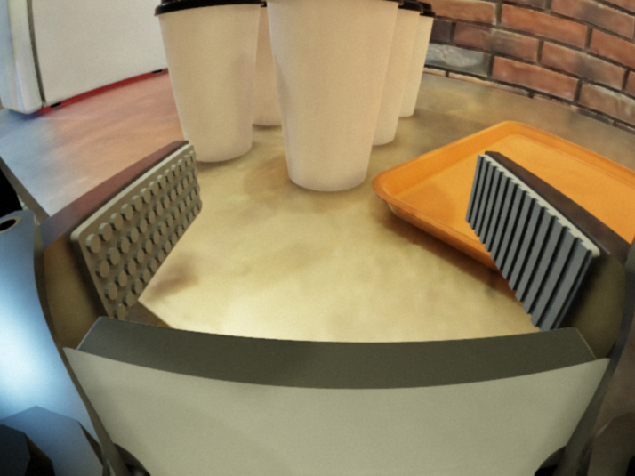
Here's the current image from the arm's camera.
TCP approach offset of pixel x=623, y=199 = 0.128 meters
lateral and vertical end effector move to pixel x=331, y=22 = left by 0.002 meters, up by 0.055 meters
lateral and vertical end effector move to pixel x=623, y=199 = right by 0.294 meters, down by 0.061 meters
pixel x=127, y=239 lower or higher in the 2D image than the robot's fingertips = lower
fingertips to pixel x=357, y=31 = right by 0.012 meters, up by 0.050 meters, forward by 0.093 meters
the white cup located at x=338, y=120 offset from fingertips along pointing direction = 0.102 meters
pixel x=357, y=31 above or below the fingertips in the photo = above
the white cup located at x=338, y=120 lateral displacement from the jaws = right by 0.002 meters
